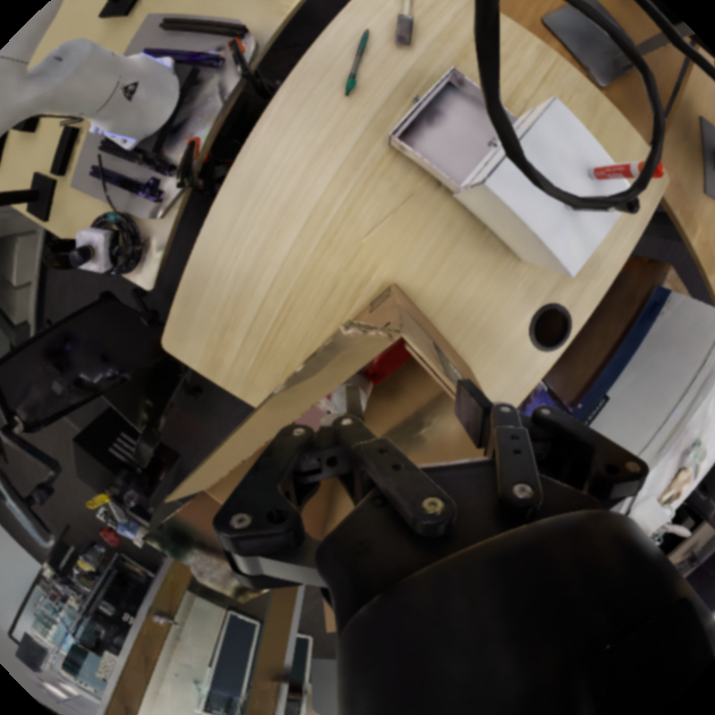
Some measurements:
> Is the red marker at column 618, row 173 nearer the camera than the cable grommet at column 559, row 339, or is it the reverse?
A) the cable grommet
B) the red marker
B
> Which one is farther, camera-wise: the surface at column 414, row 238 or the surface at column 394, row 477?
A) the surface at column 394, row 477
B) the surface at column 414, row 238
B
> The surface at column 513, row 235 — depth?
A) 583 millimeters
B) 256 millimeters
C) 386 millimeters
C
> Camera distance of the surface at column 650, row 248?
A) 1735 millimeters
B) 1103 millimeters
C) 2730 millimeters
B
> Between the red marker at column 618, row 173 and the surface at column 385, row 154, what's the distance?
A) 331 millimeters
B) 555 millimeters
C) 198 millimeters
A
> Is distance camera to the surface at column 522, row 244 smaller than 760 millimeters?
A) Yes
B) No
A
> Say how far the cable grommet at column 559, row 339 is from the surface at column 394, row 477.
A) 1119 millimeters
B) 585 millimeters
B
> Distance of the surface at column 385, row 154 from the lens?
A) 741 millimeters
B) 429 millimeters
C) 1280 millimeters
B
